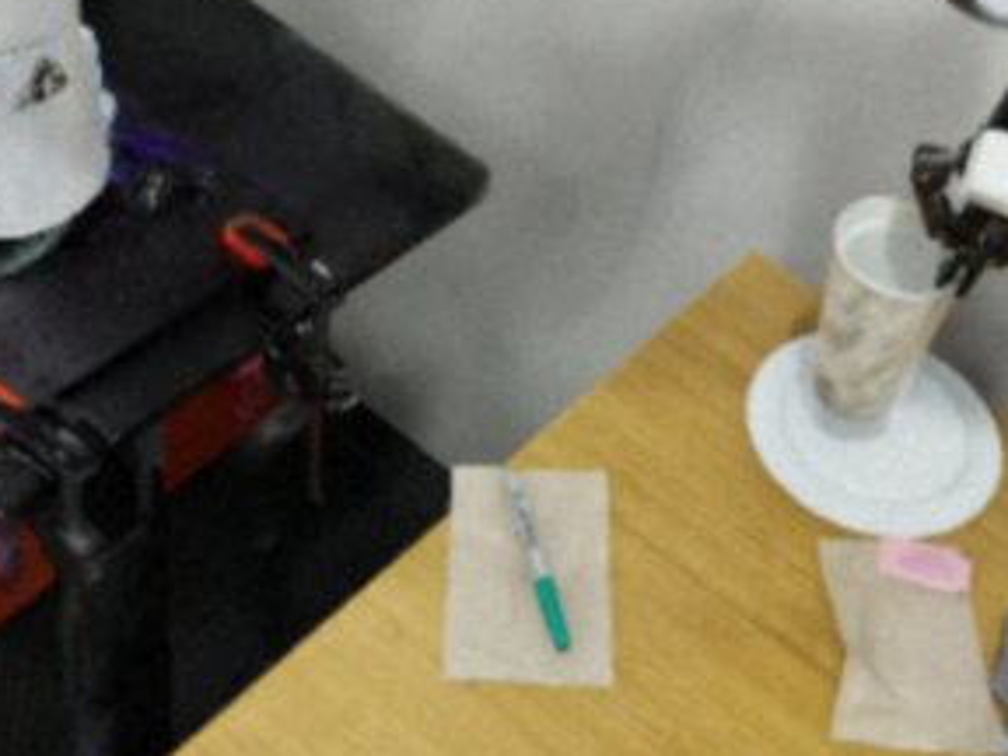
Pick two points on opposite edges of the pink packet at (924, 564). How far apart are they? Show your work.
Physical size ≈ 6.1 cm
Endpoints: (882, 552), (968, 577)
Size in the image = √((968 − 882)² + (577 − 552)²) = 90 px
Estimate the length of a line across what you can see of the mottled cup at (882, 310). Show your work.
Physical size ≈ 7.6 cm
Endpoints: (826, 282), (930, 335)
Size in the image = √((930 − 826)² + (335 − 282)²) = 117 px
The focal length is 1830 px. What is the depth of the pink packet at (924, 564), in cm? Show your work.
Depth = focal length × physical size / size in the image = 1830 × 6.1 / 90 = 124.0 cm
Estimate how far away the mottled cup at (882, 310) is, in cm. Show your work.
Depth = focal length × physical size / size in the image = 1830 × 7.6 / 117 = 118.9 cm
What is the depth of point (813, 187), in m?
1.606
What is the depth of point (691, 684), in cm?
113.6
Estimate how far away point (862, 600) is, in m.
1.205
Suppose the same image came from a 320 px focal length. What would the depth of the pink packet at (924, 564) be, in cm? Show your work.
Depth = focal length × physical size / size in the image = 320 × 6.1 / 90 = 21.7 cm
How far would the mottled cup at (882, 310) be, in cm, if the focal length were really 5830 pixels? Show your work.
Depth = focal length × physical size / size in the image = 5830 × 7.6 / 117 = 378.7 cm
